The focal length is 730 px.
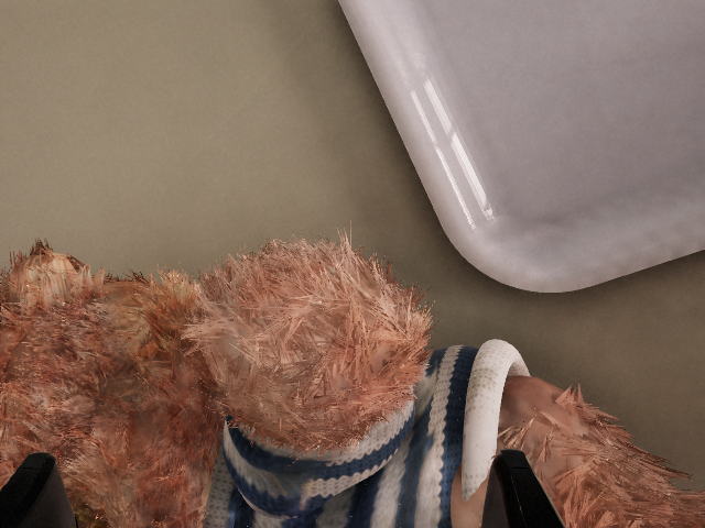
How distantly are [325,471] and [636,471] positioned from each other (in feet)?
0.250

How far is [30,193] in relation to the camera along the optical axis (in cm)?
28.2

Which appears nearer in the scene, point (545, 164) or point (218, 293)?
point (218, 293)

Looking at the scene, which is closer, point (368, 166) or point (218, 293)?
point (218, 293)

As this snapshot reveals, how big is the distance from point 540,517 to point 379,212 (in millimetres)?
144

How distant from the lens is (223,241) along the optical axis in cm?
26.4

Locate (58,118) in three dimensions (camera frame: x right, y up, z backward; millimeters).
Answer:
(-107, 53, -267)

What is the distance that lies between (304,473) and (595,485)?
6.8cm

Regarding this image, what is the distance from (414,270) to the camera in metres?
0.246

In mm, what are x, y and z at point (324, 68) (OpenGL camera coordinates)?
(-9, 62, -232)

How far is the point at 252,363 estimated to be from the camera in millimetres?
137

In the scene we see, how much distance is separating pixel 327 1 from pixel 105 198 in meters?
0.113

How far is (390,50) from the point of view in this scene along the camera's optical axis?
21.2 centimetres

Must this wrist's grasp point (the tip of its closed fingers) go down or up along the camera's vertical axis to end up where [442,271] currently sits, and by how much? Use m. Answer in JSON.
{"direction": "up", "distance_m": 0.038}

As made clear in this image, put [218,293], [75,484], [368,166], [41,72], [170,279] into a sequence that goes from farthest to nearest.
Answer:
[41,72], [368,166], [170,279], [75,484], [218,293]

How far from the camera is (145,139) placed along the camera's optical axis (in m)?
0.259

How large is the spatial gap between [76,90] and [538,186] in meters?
0.164

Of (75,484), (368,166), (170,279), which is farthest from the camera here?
(368,166)

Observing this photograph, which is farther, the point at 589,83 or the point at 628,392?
the point at 628,392

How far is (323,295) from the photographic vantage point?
14.0 centimetres

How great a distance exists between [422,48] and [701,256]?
103 millimetres

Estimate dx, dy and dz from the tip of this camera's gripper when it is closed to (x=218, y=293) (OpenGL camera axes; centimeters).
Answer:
(-1.4, 3.5, -2.0)

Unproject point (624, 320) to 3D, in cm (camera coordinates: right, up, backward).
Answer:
(8.6, -1.8, -23.1)

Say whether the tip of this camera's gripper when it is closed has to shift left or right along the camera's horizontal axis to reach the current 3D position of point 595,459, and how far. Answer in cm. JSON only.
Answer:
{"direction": "right", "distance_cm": 7.1}

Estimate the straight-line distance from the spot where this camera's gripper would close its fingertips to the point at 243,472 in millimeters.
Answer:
54

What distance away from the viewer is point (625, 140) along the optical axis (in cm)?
21.0

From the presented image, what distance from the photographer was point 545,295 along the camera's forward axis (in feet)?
0.774
